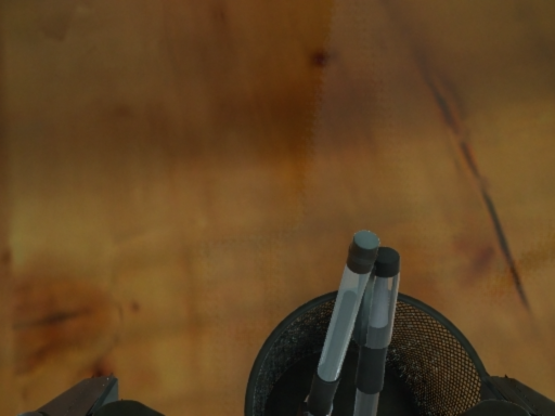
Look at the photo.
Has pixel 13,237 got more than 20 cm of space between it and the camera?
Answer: yes
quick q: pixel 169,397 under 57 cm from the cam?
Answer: yes
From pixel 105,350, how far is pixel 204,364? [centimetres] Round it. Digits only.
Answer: 5
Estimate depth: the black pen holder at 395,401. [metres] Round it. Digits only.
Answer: 0.34
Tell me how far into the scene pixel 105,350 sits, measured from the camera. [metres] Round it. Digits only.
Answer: 0.35
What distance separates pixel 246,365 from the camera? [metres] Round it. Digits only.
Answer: 0.34
